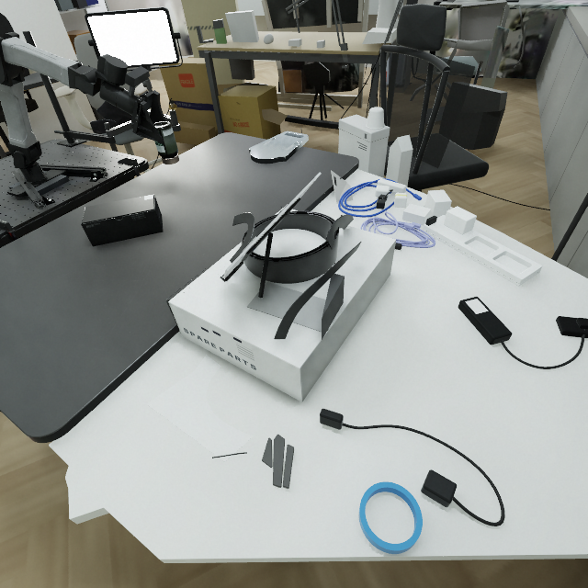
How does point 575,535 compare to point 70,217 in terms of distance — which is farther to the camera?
point 70,217

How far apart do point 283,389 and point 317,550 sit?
0.850 feet

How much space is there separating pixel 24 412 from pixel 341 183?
3.527 feet

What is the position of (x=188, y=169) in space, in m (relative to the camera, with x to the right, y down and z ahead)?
(-0.402, -0.476, 1.405)

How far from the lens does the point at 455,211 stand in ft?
3.31

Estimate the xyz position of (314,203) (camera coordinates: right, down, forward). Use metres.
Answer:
(0.066, -0.291, 1.181)

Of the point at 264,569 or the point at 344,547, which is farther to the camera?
the point at 264,569

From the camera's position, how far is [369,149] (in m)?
1.70

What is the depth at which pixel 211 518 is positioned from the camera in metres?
0.55

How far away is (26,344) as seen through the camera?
2.618ft

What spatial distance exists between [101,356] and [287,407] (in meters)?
0.41

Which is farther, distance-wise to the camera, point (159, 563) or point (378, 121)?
point (378, 121)

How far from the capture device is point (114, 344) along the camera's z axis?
78.4 centimetres

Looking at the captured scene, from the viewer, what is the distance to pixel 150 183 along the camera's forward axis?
1337mm

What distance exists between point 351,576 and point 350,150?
1706 millimetres

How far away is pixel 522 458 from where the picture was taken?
0.59m

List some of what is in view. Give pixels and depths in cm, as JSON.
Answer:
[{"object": "black box", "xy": [112, 229], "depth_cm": 104.2}, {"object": "green bottle", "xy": [163, 129], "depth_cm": 111.5}]

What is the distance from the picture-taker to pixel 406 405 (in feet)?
2.20
